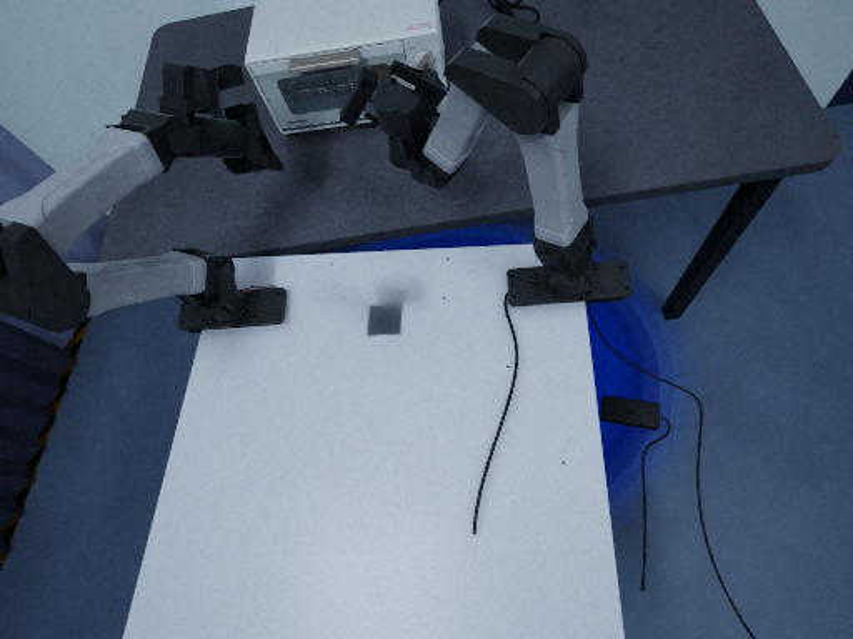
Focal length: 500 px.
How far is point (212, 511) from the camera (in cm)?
76.0
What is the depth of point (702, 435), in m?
1.421
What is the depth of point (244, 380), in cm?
85.1
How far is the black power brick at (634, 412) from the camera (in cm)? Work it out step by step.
True size ≈ 16.1 cm
Edge pixels: (601, 407), (659, 417)
Size in the image = √((659 − 601)² + (417 − 407)²) = 59 px
Distance from the camera = focal length × true size / size in the image = 500 × 16.1 / 59 = 136.4 cm
